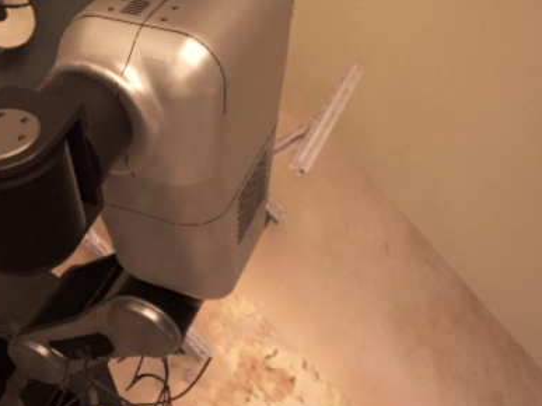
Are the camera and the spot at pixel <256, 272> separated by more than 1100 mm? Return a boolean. True
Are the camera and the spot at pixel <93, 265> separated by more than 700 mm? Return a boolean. True
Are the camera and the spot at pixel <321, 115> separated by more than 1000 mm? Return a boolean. True
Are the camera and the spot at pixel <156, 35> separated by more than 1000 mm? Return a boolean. False
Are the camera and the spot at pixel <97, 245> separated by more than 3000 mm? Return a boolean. False
